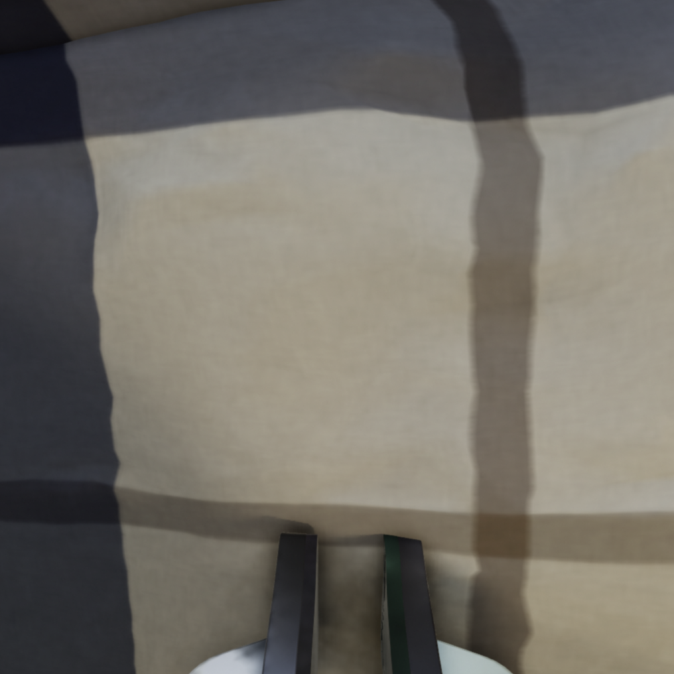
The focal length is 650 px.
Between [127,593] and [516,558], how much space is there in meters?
0.09

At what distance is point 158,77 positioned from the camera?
125 millimetres

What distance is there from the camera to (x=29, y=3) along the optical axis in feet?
0.41

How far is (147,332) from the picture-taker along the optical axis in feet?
0.42

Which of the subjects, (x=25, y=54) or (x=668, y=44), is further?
(x=25, y=54)

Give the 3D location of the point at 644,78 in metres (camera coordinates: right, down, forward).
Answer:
(0.050, -0.042, 0.106)

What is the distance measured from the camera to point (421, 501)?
118mm

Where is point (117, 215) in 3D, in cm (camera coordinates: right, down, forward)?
(-4.2, -2.3, 12.4)

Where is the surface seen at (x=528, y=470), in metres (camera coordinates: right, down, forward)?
(0.033, 0.023, 0.113)

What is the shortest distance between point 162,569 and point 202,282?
0.206 ft

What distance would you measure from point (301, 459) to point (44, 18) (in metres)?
0.10

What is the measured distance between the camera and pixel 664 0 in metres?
0.11

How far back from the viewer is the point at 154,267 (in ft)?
0.41

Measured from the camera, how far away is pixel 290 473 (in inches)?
4.88

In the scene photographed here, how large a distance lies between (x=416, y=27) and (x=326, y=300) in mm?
51

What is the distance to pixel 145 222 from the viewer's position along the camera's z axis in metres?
0.12

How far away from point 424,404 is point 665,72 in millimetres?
67

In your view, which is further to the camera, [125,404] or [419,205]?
[125,404]

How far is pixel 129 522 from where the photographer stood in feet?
0.45

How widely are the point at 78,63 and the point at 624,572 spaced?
0.455 ft

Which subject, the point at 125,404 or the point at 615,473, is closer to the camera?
the point at 615,473
